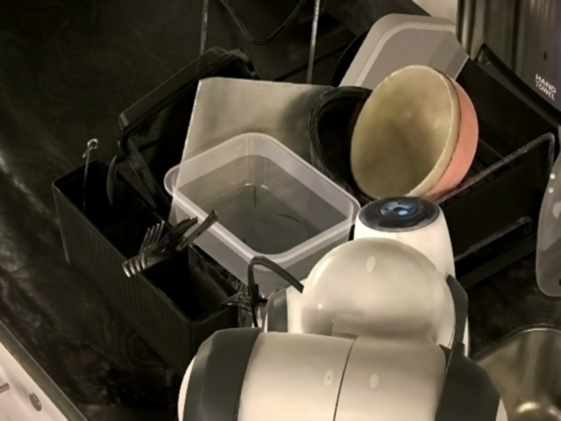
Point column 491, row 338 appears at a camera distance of 7ft.
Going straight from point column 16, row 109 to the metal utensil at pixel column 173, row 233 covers 2ft.
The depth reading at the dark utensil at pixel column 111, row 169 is 7ft.
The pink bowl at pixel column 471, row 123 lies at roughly 7ft from the camera.
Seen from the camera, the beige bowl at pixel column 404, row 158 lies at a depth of 7ft.
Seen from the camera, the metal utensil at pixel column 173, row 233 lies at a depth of 7ft.
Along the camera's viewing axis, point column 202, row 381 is 5ft out.
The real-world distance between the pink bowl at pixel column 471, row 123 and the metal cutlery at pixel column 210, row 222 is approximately 1ft.
